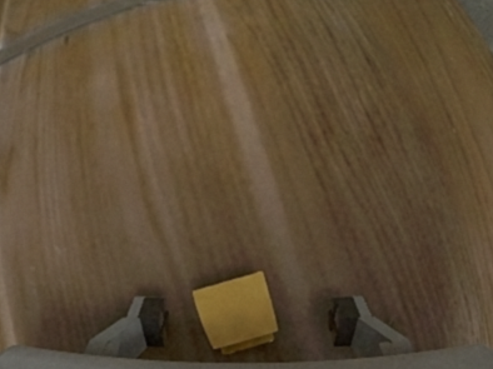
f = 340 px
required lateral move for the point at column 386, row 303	right
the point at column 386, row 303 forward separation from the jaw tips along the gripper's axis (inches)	0.5
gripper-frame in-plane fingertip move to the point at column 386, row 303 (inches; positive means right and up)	3.0, -0.4
